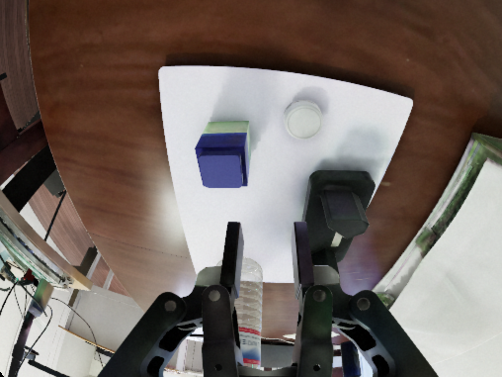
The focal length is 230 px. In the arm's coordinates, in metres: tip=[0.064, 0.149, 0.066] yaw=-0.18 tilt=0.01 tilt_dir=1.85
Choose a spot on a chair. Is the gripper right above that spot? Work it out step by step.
Chair: pixel (16, 148)
Where the gripper would land: (267, 155)
Gap right in the picture ~ -0.298 m
Gap up in the picture ~ 0.036 m
Picture right, in the arm's axes = (cos(yaw), sin(yaw)) = (cos(-0.18), sin(-0.18)) = (0.984, -0.179)
Picture up, in the arm's axes = (-sin(yaw), cos(yaw)) = (0.179, 0.984)
Move = gap right * picture right + gap up * picture up = -0.298 * (0.984, -0.179) + 0.036 * (0.179, 0.984) = (-0.287, 0.089) m
Target = tip + move = (0.064, 0.149) + (-0.287, 0.089) = (-0.223, 0.238) m
Length of the move = sqrt((-0.287)**2 + 0.089**2) = 0.300 m
Lined up (within 0.02 m)? 0.300 >= 0.02, so no
